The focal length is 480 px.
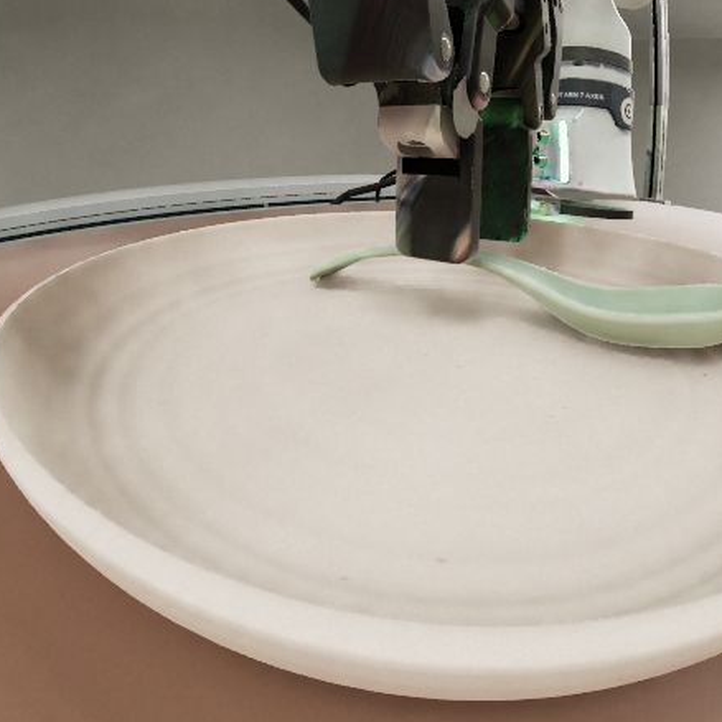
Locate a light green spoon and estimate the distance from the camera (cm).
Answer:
(612, 322), 10.6 cm

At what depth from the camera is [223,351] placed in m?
0.117

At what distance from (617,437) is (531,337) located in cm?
5.1

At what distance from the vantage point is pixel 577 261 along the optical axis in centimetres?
17.3

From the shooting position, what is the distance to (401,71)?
0.262 feet

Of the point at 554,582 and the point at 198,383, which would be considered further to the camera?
the point at 198,383

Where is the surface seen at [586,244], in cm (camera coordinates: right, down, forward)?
(9.0, -4.6, 17.2)

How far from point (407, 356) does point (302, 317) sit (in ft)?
0.138

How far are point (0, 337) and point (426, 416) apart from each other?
75 millimetres

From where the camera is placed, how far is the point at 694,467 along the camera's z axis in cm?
6.5

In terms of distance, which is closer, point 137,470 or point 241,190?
point 137,470

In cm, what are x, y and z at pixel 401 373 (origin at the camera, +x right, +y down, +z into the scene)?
(0.9, 0.3, 10.4)

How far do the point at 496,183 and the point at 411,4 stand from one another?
8.5 cm

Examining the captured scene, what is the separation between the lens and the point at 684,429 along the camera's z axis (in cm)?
7.6

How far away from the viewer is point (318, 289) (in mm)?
170

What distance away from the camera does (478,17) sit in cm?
8.7

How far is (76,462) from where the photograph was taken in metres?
0.059

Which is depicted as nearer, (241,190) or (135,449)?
(135,449)
